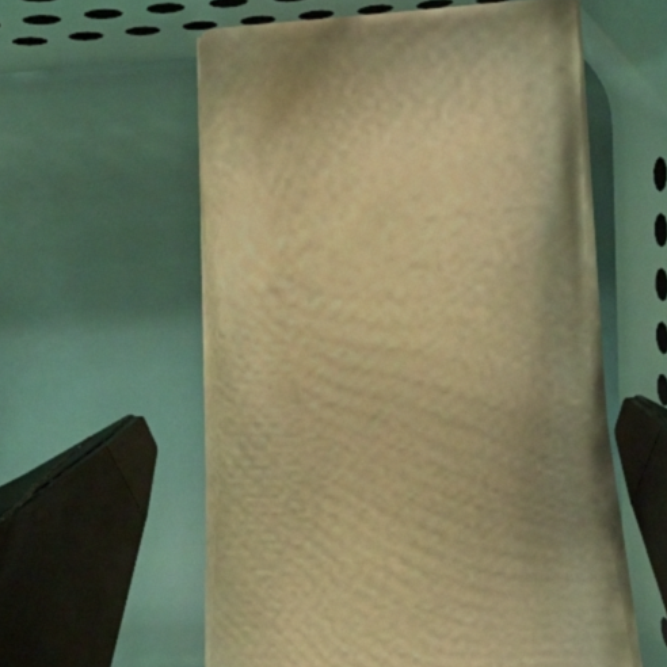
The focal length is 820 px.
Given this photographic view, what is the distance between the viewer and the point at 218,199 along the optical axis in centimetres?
13.4

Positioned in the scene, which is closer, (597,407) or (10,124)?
(597,407)

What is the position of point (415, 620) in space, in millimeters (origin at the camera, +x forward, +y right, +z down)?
(147, 14, 50)

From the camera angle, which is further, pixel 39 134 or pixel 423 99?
pixel 39 134

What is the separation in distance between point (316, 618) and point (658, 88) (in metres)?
0.109

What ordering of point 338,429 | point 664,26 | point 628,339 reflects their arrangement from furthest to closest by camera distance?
point 628,339
point 338,429
point 664,26

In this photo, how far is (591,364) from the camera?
0.433 feet

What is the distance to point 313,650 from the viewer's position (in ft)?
0.501

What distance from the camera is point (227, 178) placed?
0.133m

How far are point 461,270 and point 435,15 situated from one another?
3.9cm

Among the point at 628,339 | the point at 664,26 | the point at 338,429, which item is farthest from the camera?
the point at 628,339

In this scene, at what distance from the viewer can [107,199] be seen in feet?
0.548

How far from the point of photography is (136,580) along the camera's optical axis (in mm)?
189

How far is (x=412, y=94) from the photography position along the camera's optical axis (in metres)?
0.122

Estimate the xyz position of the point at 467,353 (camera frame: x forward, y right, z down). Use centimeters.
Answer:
(13.2, 2.2, 0.3)

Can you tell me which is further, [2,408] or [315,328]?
[2,408]

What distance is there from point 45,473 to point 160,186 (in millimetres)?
69

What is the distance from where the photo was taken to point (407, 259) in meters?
0.127

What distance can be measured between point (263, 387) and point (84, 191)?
6.1 cm

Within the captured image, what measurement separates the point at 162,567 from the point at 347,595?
0.186 feet

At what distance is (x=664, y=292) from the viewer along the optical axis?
16.7 cm

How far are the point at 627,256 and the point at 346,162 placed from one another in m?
0.065

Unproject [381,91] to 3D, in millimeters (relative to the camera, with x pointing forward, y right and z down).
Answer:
(123, 7, -37)
